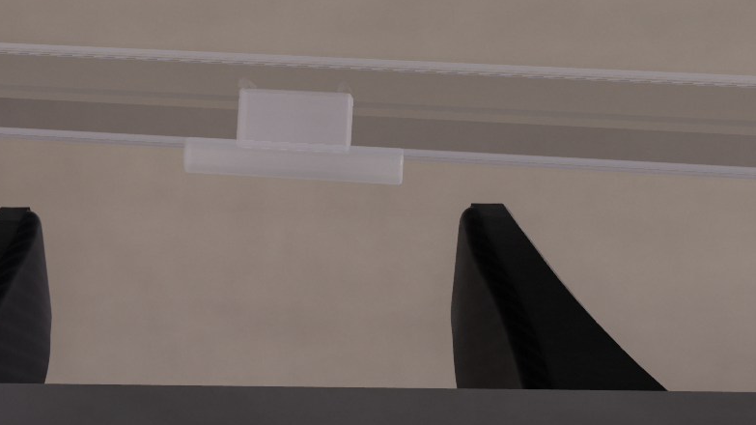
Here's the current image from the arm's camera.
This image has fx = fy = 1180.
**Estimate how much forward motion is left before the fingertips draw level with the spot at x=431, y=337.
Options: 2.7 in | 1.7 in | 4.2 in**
2.7 in

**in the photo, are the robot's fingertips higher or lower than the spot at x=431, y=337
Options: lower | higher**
higher

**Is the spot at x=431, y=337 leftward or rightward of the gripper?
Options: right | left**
right

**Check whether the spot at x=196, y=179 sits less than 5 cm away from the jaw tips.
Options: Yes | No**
No

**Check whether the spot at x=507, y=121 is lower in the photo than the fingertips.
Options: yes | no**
no

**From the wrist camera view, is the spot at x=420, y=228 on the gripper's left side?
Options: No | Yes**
No

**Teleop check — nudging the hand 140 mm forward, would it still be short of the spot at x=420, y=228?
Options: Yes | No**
No

